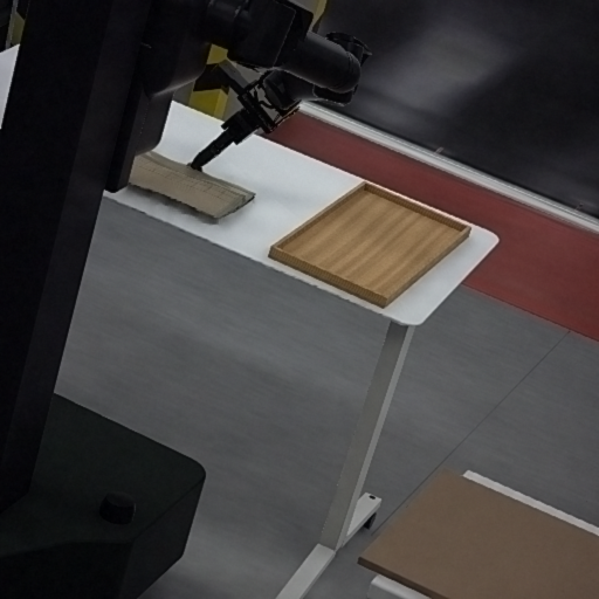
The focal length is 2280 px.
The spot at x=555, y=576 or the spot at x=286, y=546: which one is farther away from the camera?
The spot at x=286, y=546
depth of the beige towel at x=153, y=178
4.67 m
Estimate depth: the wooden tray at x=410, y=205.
4.92 m
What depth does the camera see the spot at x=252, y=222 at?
4.66 m
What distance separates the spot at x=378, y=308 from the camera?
4.46 m
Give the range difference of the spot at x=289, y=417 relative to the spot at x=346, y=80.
1.43 m
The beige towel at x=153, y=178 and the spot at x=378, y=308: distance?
0.56 m
